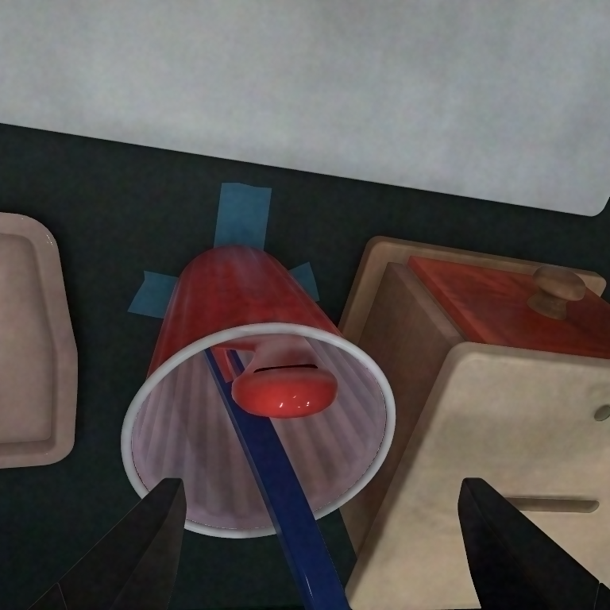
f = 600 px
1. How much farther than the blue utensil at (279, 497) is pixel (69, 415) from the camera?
9.2 centimeters.
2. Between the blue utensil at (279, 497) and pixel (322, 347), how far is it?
8.1 centimeters.
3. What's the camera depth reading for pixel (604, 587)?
9.5 centimeters.
